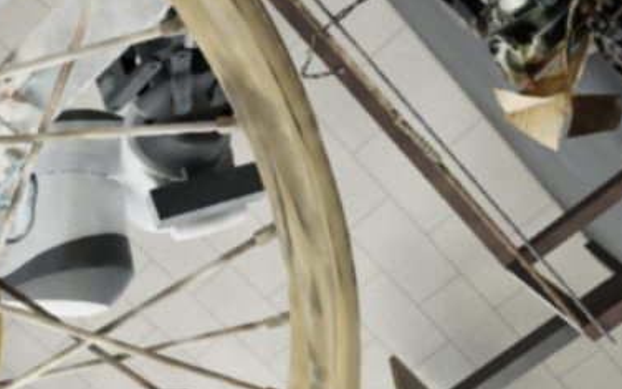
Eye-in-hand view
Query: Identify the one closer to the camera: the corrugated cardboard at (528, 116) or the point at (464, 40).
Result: The corrugated cardboard at (528, 116).
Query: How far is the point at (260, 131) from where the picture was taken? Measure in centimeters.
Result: 15 cm.
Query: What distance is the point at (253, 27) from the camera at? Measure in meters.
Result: 0.14 m.
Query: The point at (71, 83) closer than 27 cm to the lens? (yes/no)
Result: Yes.
